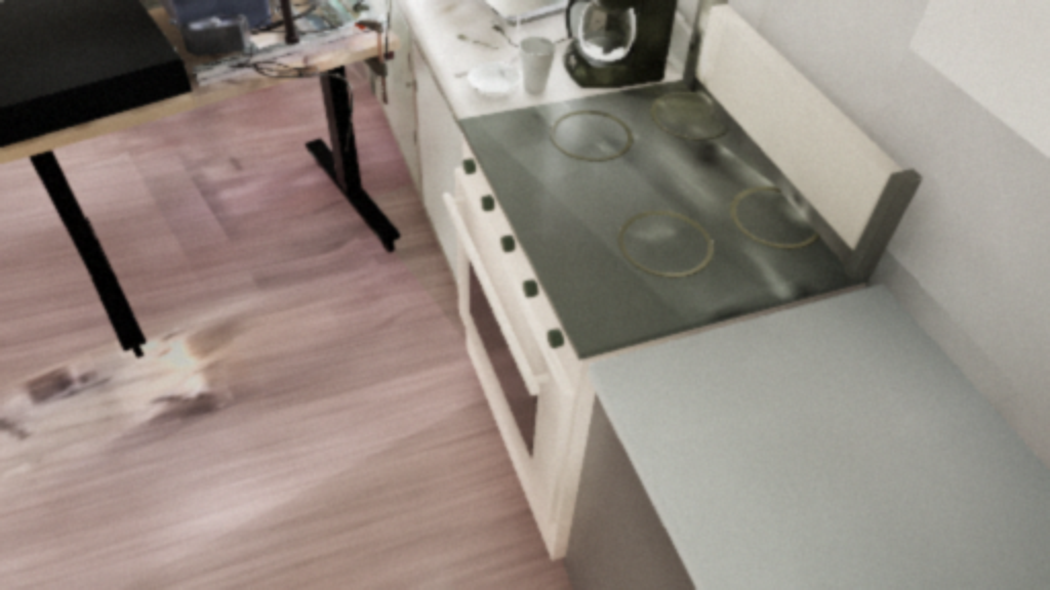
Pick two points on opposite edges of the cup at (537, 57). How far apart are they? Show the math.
Physical size ≈ 13.8 cm
Opposite edges: (537, 36), (537, 93)
Size in pixels = 93 - 36 = 57 px
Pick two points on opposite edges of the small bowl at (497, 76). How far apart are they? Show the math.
Physical size ≈ 13.5 cm
Opposite edges: (467, 78), (520, 78)
Size in pixels = 520 - 467 = 53 px
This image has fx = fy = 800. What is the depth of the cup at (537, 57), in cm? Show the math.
Distance = focal length × physical size / size in pixels = 800 × 13.8 / 57 = 193.7 cm
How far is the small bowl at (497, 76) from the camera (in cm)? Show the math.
Distance = focal length × physical size / size in pixels = 800 × 13.5 / 53 = 203.8 cm
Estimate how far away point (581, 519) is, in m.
1.853
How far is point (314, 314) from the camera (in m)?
2.689
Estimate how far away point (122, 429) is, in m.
2.360
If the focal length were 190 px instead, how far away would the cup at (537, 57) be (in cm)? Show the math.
Distance = focal length × physical size / size in pixels = 190 × 13.8 / 57 = 46.0 cm
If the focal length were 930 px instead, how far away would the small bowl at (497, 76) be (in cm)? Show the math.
Distance = focal length × physical size / size in pixels = 930 × 13.5 / 53 = 236.9 cm
